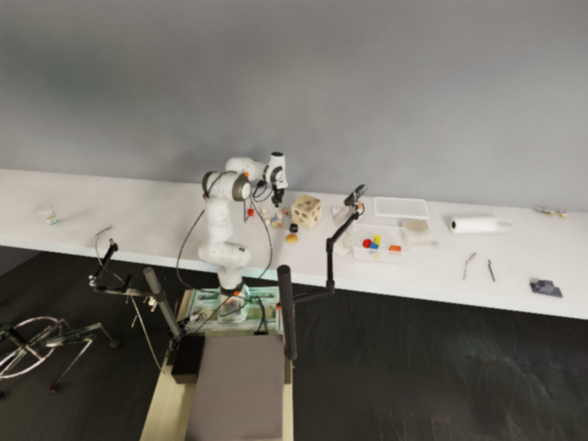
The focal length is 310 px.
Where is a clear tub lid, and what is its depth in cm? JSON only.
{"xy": [405, 210], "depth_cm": 203.7}
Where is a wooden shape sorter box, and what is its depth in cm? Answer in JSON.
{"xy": [313, 204], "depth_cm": 192.7}
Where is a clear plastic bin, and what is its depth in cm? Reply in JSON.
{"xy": [399, 237], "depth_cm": 178.1}
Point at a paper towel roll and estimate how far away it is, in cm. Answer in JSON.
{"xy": [483, 223], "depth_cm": 179.1}
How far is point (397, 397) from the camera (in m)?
2.151
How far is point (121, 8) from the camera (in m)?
1.696
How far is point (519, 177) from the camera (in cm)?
188.8
